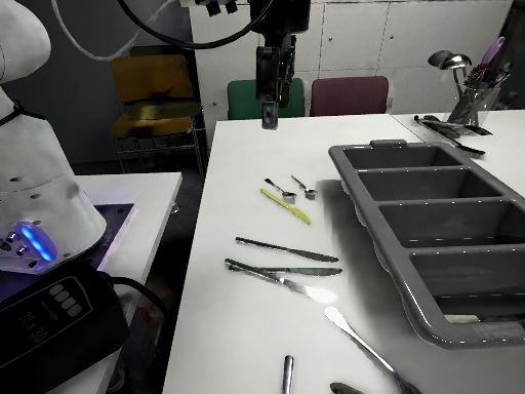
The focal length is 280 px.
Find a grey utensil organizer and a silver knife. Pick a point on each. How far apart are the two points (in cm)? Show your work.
Grey utensil organizer: pixel (400, 196), depth ≈ 65.4 cm
Silver knife: pixel (314, 255), depth ≈ 55.1 cm
Gap across the image ≈ 25.3 cm
Depth gap = 65.4 - 55.1 = 10.3 cm
Straight-line distance = sqrt(gap across the image^2 + depth gap^2) = sqrt(25.3^2 + 10.3^2) = 27.3 cm
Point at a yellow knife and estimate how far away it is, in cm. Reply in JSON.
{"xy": [300, 215], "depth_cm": 65.1}
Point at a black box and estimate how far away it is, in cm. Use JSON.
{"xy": [84, 322], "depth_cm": 35.0}
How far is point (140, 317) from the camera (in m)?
0.74
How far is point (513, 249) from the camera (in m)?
0.42
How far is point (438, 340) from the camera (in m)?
0.32
